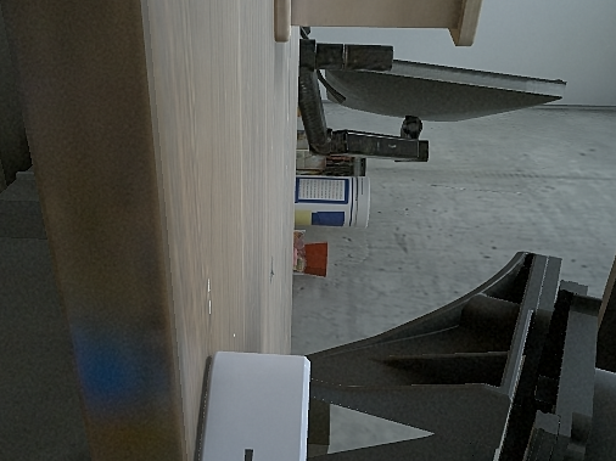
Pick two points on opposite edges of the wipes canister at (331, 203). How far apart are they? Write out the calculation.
Real span ≈ 10.0 cm
Opposite edges: (331, 225), (332, 176)
Apparent span = √((332 − 331)² + (225 − 176)²) = 49 px
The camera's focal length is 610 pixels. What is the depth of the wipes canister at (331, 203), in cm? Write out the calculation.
Depth = focal length × real span / apparent span = 610 × 10.0 / 49 = 124.5 cm
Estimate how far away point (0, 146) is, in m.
1.761
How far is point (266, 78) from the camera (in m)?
0.316
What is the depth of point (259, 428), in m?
0.155
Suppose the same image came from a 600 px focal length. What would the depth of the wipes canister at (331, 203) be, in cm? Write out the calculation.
Depth = focal length × real span / apparent span = 600 × 10.0 / 49 = 122.4 cm
